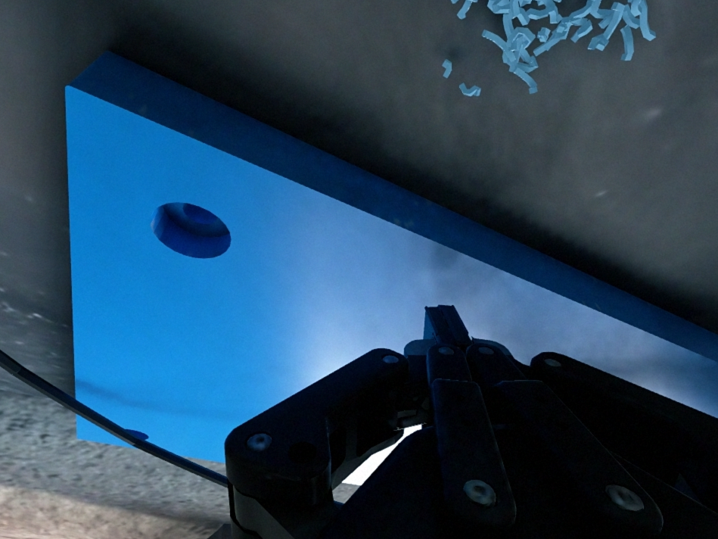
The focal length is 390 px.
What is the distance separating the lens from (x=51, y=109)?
0.455ft

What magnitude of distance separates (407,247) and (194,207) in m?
0.091

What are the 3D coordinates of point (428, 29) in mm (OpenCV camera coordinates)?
(21, -72, 117)

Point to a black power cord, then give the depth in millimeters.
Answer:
(4, 361), 228 millimeters

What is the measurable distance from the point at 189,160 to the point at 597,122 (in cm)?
13.9

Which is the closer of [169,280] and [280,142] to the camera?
[280,142]

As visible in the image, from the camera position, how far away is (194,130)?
0.121 m

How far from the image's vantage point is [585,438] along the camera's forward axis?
0.083 meters

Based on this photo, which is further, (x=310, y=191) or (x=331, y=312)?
(x=331, y=312)

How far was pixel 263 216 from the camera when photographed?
143mm

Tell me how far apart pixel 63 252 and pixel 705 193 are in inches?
11.56

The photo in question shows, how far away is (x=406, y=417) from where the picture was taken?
0.391ft

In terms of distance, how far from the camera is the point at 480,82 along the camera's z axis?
128 millimetres

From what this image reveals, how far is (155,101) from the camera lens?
0.120m

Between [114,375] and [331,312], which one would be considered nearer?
[331,312]

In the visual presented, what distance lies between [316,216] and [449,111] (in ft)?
0.194

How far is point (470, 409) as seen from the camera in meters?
0.091

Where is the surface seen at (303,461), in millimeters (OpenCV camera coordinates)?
(-12, 41, 84)
